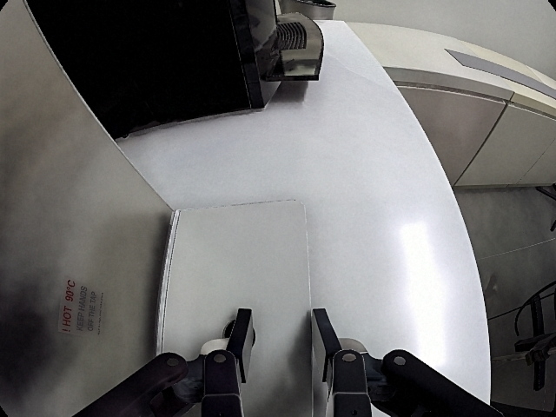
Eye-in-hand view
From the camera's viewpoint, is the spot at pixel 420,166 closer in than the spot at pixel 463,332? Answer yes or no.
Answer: No.
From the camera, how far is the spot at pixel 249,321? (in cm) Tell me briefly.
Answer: Looks like 10.5 cm.
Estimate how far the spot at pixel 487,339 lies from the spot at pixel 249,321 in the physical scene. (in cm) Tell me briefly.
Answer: roughly 17.9 cm
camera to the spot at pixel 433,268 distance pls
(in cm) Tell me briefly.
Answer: Looks like 14.4 cm.
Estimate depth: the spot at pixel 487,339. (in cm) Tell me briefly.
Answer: Roughly 10.7 cm from the viewpoint.
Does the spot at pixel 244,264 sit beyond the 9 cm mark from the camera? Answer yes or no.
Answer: Yes.
